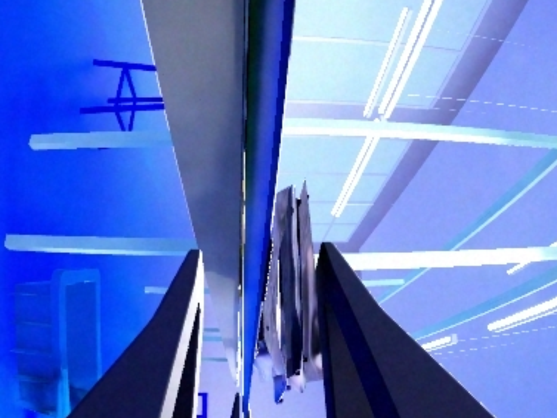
Query: I need the actual distance from the spot at pixel <107, 403> to the spot at pixel <342, 378>, not the on-screen one. Use cm. Leave out the unit.
Result: 6.5
Query: For this image, is the camera closer to the spot at pixel <342, 378> or not, when compared with the spot at pixel <263, 358>? Yes or no?
Result: Yes.
Query: What depth does the camera see the spot at pixel <107, 403> at? Use cm. Leave out the unit.
Result: 6.5
